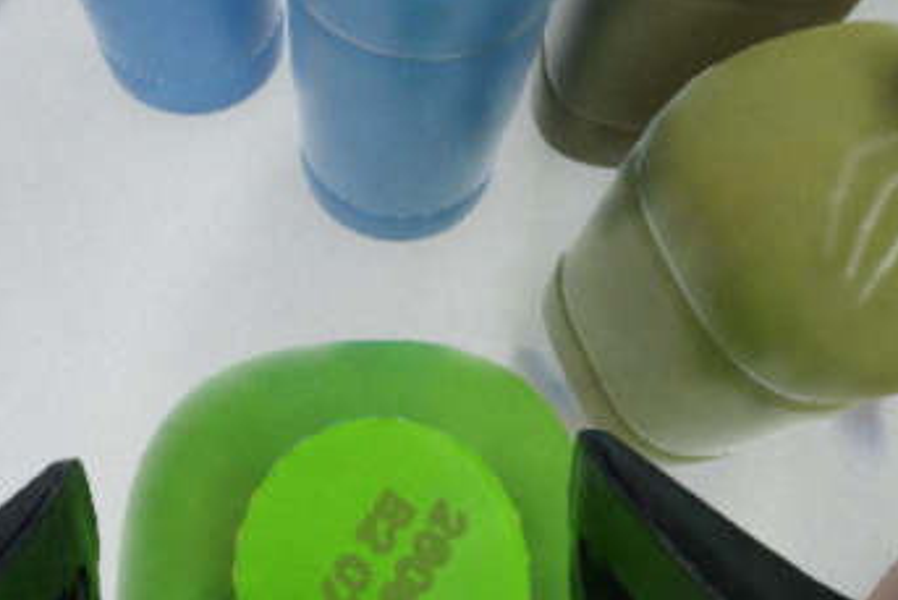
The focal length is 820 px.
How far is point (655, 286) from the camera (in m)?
0.215
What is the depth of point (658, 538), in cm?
7.4
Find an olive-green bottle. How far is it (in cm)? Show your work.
Position in the image: (721, 292)
Edge pixels: (741, 49), (868, 403)
Span in pixels = sqrt((868 - 741)^2 + (403 - 49)^2) = 376 px
True span: about 8.4 cm
Distance = focal length * true span / span in pixels = 820 * 8.4 / 376 = 18.3 cm
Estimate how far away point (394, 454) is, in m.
0.087
